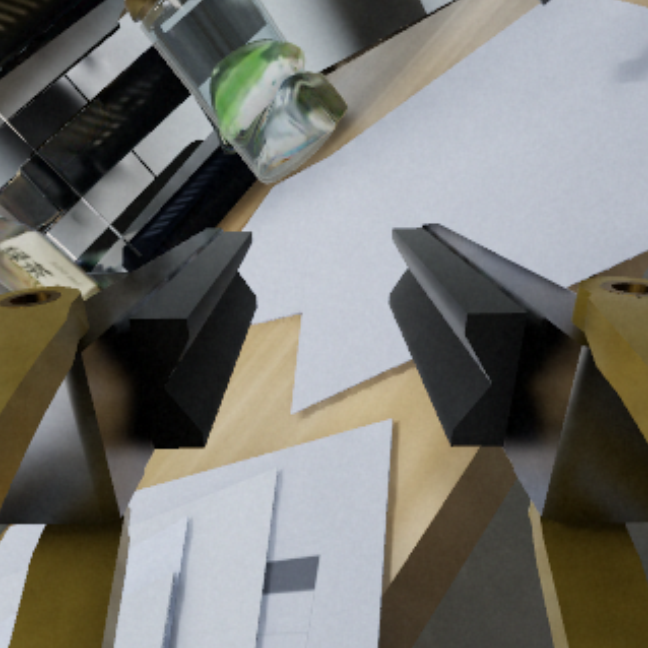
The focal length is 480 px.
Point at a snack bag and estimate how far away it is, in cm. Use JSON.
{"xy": [319, 102], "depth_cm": 45.0}
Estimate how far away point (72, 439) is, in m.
0.05
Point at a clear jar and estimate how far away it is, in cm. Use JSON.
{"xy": [200, 23], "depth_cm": 39.4}
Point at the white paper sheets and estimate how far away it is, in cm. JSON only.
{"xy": [218, 533], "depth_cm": 18.4}
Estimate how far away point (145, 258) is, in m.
0.49
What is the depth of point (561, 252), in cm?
16.8
